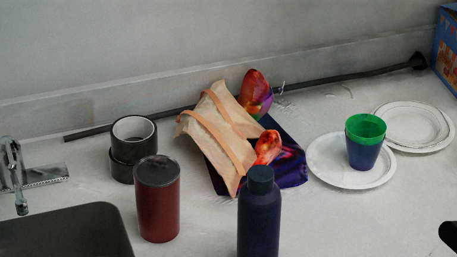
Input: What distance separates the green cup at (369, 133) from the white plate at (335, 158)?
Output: 0.09 meters or so.
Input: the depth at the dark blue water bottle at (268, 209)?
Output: 1.47 meters.
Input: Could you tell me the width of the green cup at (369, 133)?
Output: I'd say 0.08 meters.
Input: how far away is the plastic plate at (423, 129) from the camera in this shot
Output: That's 1.90 meters.
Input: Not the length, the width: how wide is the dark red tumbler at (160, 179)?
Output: Best guess: 0.08 meters.
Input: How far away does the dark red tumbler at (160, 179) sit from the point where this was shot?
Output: Looks like 1.56 meters.
